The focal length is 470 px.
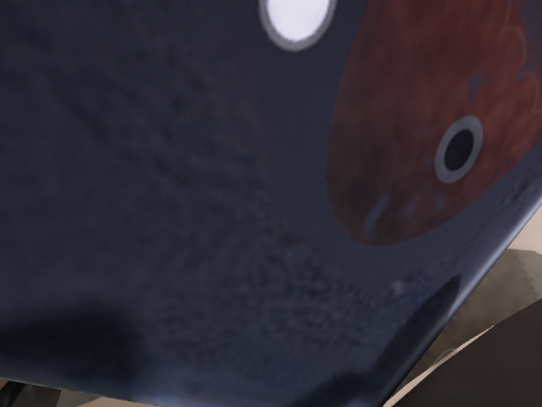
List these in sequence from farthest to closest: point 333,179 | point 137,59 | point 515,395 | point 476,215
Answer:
point 515,395, point 476,215, point 333,179, point 137,59

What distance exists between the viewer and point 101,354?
0.082m

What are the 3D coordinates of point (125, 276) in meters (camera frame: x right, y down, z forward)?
(-0.023, 0.012, 0.078)

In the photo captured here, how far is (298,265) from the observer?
0.092m

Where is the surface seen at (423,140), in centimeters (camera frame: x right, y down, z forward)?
(3.1, -1.3, 9.2)

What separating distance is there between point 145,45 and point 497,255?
0.104 m

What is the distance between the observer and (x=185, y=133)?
7.2 centimetres

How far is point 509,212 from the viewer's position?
0.116 m

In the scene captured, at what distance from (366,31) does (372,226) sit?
1.53 inches

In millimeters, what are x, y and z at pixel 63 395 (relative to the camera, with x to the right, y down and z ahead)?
(-56, 53, 134)

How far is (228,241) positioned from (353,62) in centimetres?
3.7

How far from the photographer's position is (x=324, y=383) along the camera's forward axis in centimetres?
11.3

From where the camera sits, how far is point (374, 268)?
0.336ft

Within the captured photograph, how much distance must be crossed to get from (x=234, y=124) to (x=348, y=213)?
0.101ft

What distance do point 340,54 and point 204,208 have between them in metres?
0.033

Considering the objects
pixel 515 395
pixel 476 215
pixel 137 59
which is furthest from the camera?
pixel 515 395

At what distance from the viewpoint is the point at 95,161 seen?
6.8cm

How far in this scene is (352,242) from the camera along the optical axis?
9.6 centimetres

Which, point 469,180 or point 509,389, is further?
point 509,389

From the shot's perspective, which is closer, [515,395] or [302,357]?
[302,357]

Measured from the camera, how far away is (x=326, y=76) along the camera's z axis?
0.077 meters

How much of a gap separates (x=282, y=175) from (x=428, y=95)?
0.108ft

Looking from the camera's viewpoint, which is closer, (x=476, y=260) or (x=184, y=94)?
(x=184, y=94)
